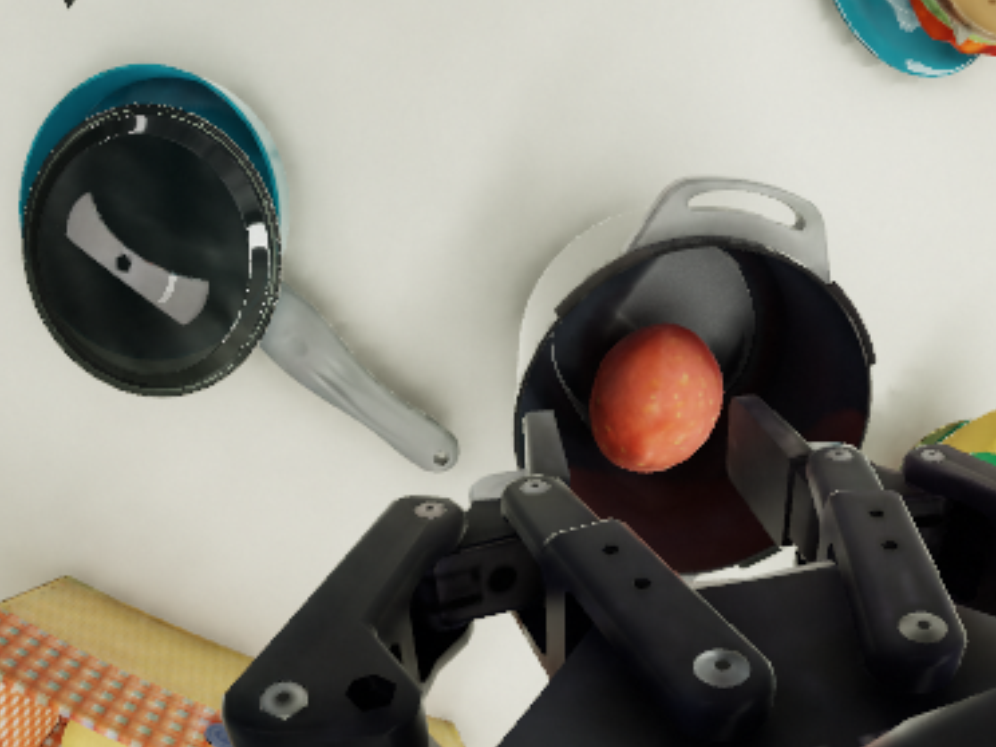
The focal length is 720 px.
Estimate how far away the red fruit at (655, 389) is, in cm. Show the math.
Physical span ≈ 5.3 cm
Edge pixels: (655, 324), (655, 470)
Span in the image = 470 − 324 = 146 px
Depth = focal length × physical span ÷ span in the image = 720 × 5.3 ÷ 146 = 26.1 cm
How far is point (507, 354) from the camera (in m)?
0.289
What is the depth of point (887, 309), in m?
0.290
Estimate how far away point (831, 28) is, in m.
0.258
